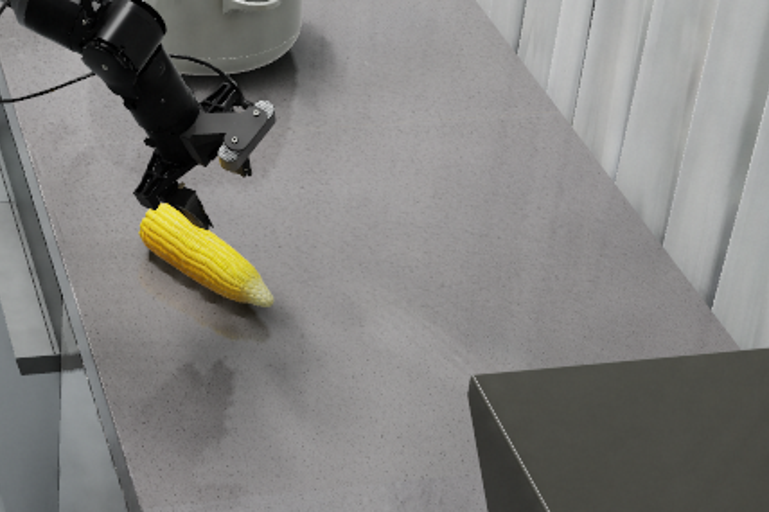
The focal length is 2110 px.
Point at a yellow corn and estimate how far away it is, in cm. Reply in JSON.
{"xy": [216, 273], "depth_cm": 207.1}
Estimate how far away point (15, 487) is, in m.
2.841
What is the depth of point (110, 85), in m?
1.901
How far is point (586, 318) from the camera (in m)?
2.119
